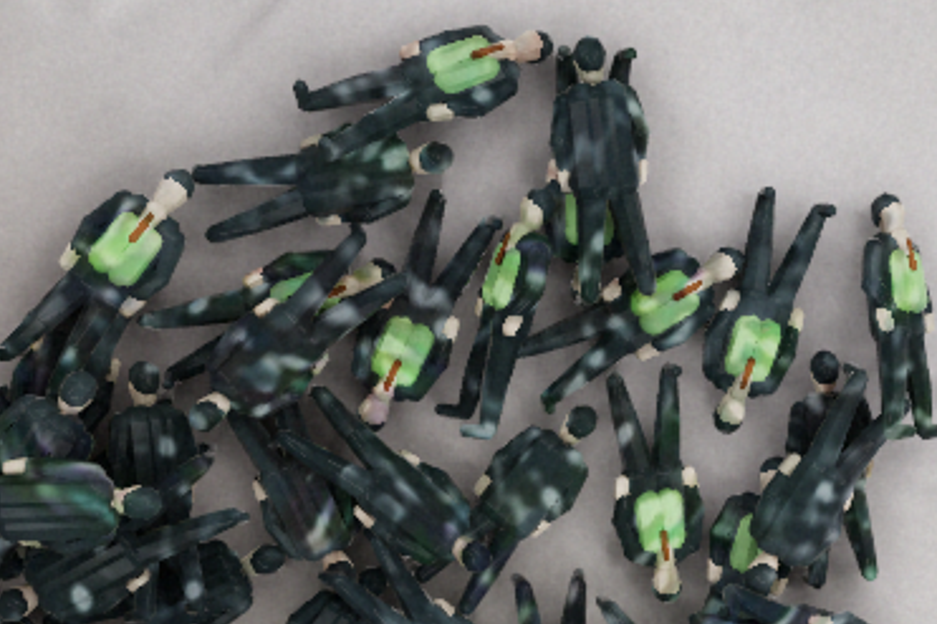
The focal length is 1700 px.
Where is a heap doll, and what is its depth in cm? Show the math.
Location: (147, 256)
Edge pixels: (65, 248), (143, 303)
Span in pixels = √((143 - 65)² + (303 - 248)²) = 95 px
Real span ≈ 1.2 cm
Depth = focal length × real span / span in pixels = 1700 × 1.2 / 95 = 21.5 cm
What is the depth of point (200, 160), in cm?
22.9
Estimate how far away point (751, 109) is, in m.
0.236
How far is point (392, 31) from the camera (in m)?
0.228
